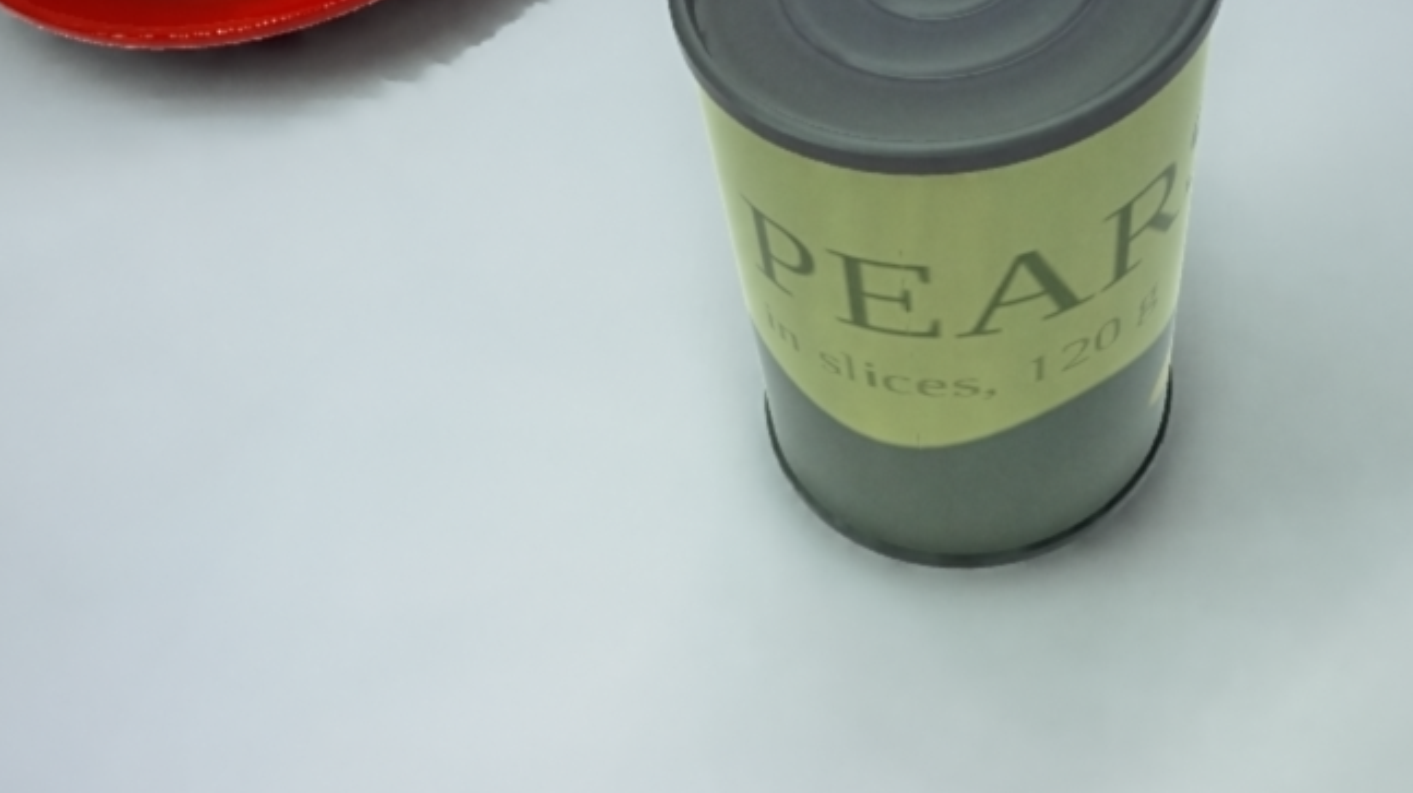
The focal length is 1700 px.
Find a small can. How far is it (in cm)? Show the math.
Position in the image: (929, 405)
Endpoints: (705, 127), (1189, 192)
Size in the image = √((1189 - 705)² + (192 - 127)²) = 488 px
True size ≈ 4.0 cm
Distance = focal length × true size / size in the image = 1700 × 4.0 / 488 = 13.9 cm
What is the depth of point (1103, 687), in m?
0.164
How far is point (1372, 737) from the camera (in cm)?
15.8
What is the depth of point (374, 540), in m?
0.185
